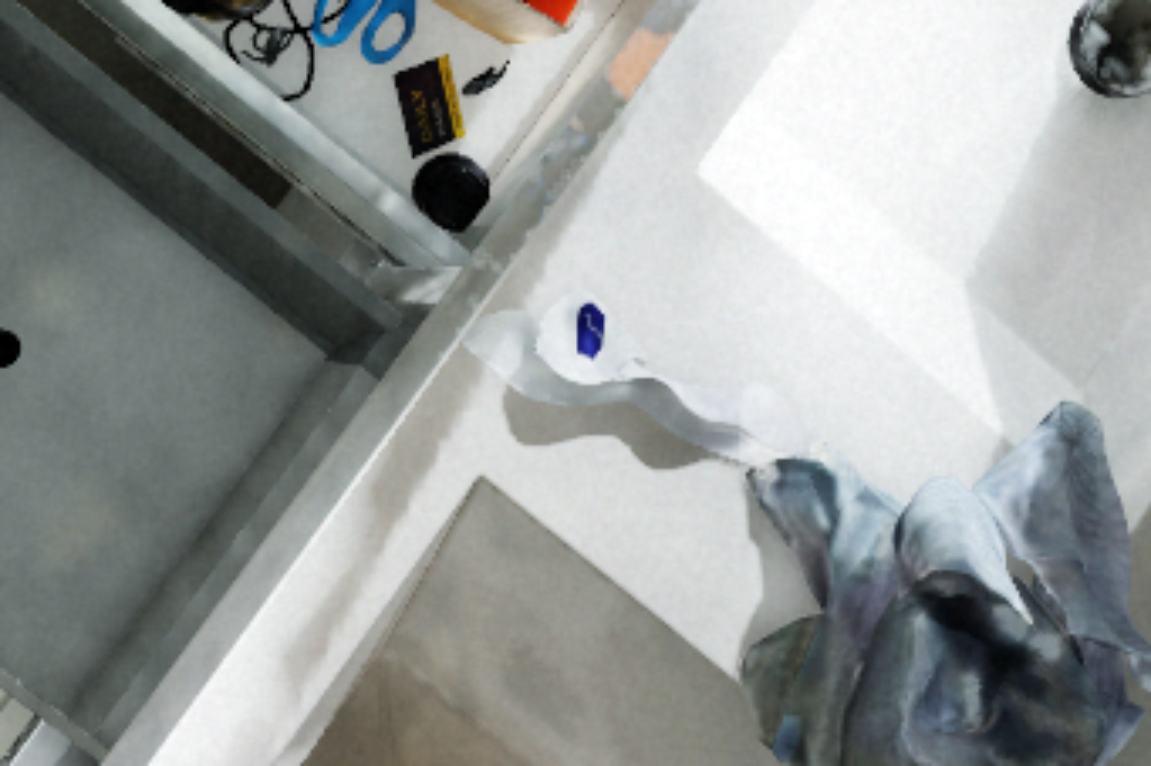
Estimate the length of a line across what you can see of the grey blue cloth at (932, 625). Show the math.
Real size ~ 21.0 cm
Edge pixels: (746, 654), (1126, 596)
Size in the image = sqrt((1126 - 746)**2 + (654 - 596)**2) = 384 px
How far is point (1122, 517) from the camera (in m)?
1.499
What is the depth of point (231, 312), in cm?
164.2
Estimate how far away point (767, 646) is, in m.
1.426
